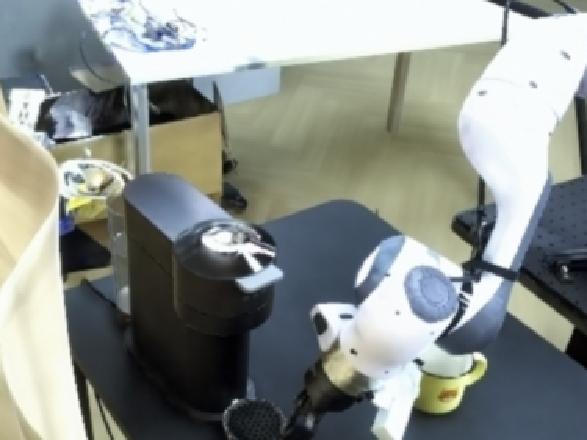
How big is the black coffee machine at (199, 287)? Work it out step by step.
Physical size ≈ 33.8 cm
Edges: (192, 420), (204, 194)
Size in the image = sqrt((204 - 192)^2 + (420 - 194)^2) = 226 px
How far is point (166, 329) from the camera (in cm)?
121.0
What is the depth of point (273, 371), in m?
1.313
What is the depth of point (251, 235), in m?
1.070
